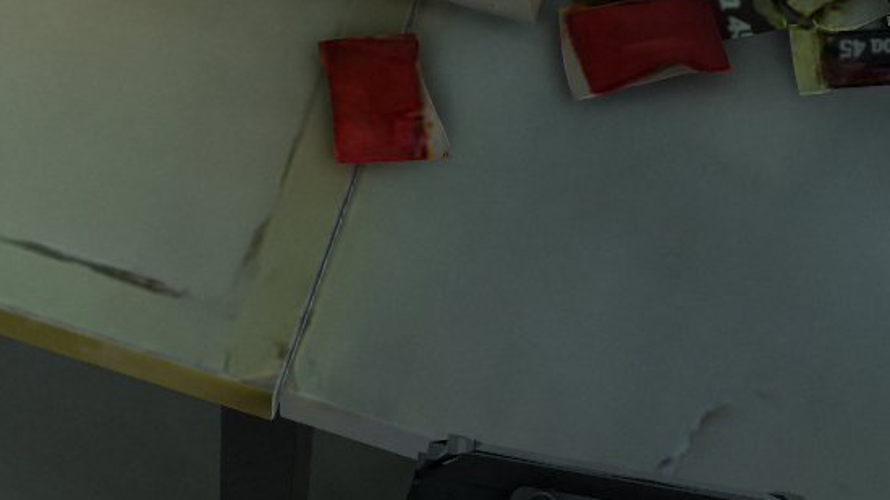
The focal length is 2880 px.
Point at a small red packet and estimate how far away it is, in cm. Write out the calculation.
Position in the image: (591, 42)
Endpoints: (563, 55), (716, 25)
Apparent size = sqrt((716 - 563)^2 + (55 - 25)^2) = 156 px
True size: about 5.8 cm
Depth = focal length * true size / apparent size = 2880 * 5.8 / 156 = 107.1 cm
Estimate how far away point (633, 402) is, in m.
1.00
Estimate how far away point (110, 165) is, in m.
1.04
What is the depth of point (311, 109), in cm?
105.5
